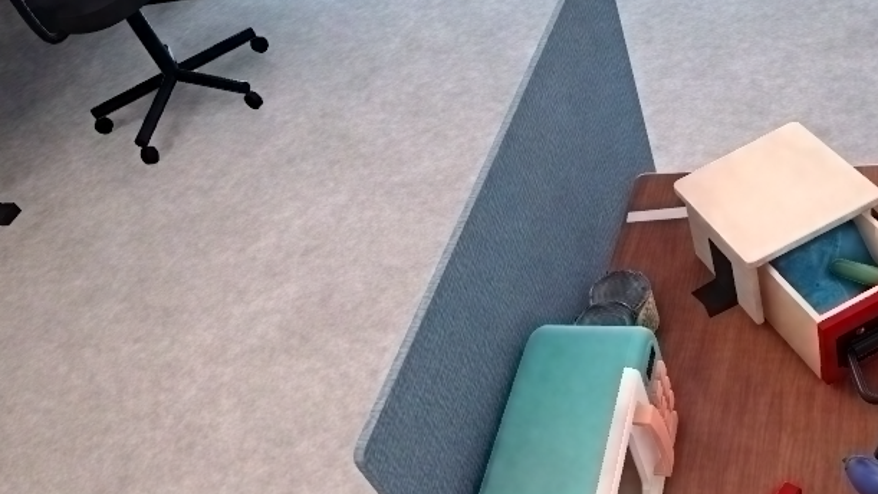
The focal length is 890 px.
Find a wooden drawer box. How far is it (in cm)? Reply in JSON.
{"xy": [739, 203], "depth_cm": 88.6}
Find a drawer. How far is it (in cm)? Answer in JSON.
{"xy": [864, 329], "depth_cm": 80.6}
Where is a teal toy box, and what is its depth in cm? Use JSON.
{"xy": [607, 478], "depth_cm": 66.4}
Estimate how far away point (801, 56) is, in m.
2.285
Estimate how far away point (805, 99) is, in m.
2.171
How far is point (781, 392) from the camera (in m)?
0.854
